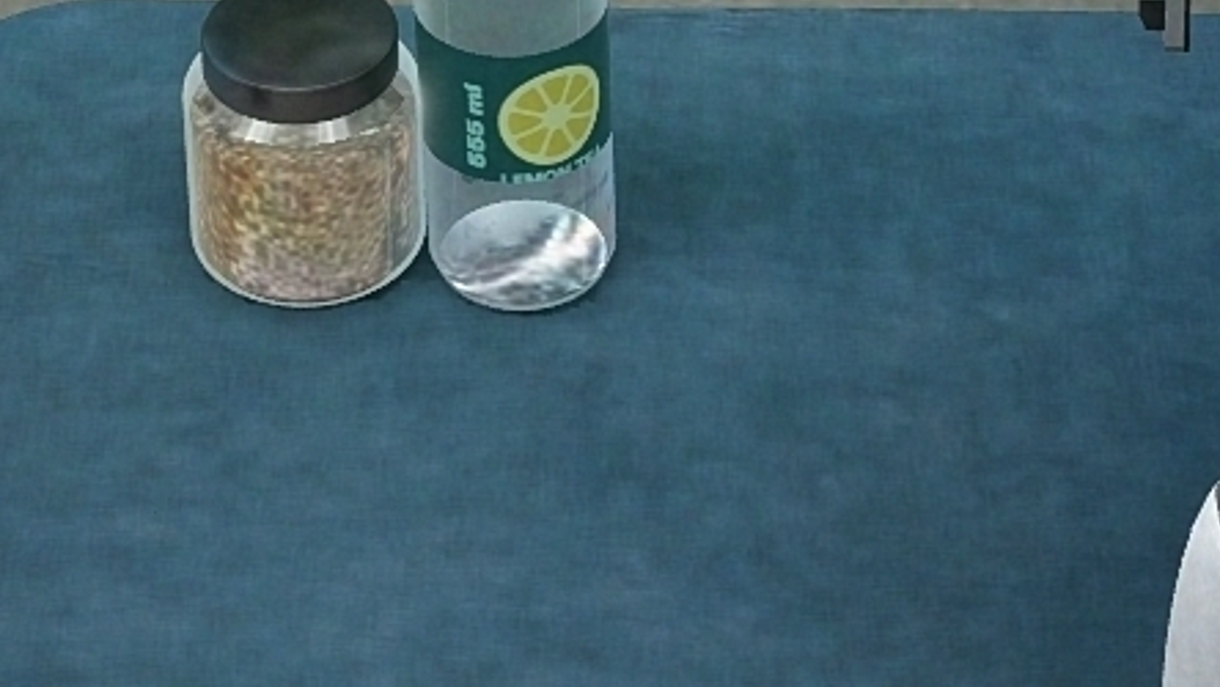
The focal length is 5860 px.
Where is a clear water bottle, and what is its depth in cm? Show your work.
Position in the image: (534, 136)
Endpoints: (417, 52), (609, 43)
Apparent size = sqrt((609 - 417)**2 + (52 - 43)**2) = 192 px
True size ~ 6.2 cm
Distance = focal length * true size / apparent size = 5860 * 6.2 / 192 = 189.2 cm
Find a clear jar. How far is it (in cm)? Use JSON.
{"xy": [320, 204], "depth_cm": 193.3}
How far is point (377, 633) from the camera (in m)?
1.835
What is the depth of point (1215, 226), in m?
1.980
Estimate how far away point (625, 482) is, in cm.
188.7
